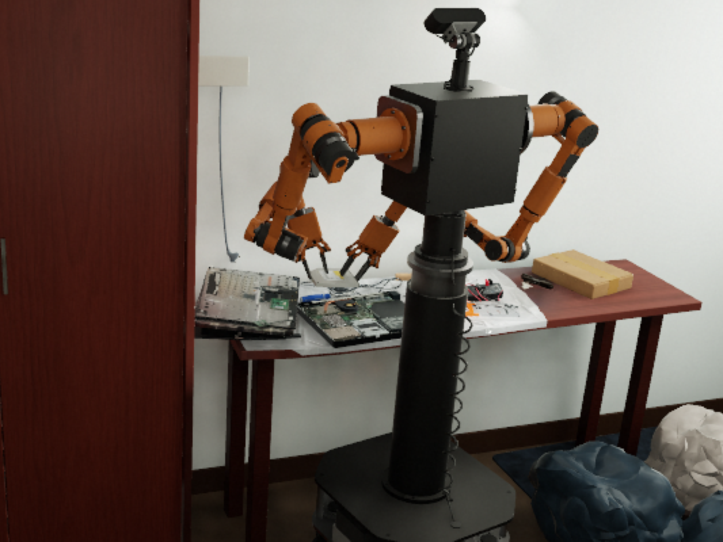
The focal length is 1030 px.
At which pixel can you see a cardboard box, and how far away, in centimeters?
(590,279), 325.9 centimeters

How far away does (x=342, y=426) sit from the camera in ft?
11.481

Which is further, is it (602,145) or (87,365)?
(602,145)

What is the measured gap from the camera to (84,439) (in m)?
2.639

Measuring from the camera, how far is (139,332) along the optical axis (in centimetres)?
256.7

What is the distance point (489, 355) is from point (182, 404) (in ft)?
4.313

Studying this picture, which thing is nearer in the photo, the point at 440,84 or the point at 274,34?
the point at 440,84

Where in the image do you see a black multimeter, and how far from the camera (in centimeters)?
[475, 294], 312.8 centimeters

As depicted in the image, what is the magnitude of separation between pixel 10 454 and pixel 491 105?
147.9 centimetres

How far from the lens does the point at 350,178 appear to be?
3170mm

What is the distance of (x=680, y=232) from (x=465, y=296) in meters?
1.474

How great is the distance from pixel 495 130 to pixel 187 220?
2.474 feet

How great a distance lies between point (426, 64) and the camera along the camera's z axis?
3.123 metres

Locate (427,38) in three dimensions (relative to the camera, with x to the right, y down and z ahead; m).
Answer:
(0.200, -0.698, 3.094)

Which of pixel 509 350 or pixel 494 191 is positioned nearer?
pixel 494 191

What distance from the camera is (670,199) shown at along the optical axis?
3656 mm

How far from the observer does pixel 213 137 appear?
116.73 inches

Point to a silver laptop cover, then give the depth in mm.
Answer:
(224, 296), 2872 mm

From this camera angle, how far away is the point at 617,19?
3.309m

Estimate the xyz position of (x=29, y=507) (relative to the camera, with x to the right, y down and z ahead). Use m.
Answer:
(-0.863, 0.615, 2.672)
